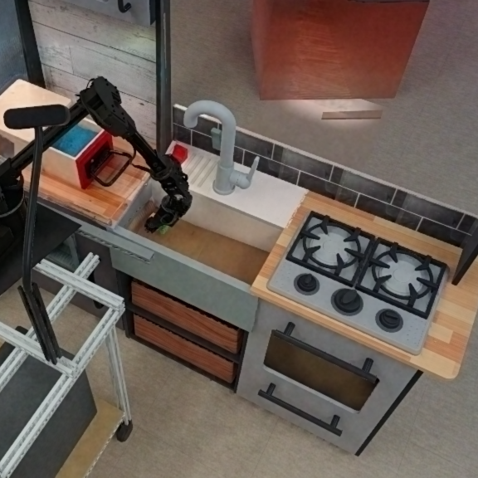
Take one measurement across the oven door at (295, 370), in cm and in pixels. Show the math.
Physical size ~ 31.0 cm
Opposite edges: (245, 348), (385, 411)
Size in pixels = sqrt((385 - 245)**2 + (411 - 348)**2) = 154 px
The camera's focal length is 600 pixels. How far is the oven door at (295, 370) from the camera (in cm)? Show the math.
Depth = focal length * physical size / size in pixels = 600 * 31.0 / 154 = 120.8 cm
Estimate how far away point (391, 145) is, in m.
2.10
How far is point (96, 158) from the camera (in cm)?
128.6
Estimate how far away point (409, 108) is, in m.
2.21
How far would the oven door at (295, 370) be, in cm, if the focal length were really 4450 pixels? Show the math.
Depth = focal length * physical size / size in pixels = 4450 * 31.0 / 154 = 895.8 cm
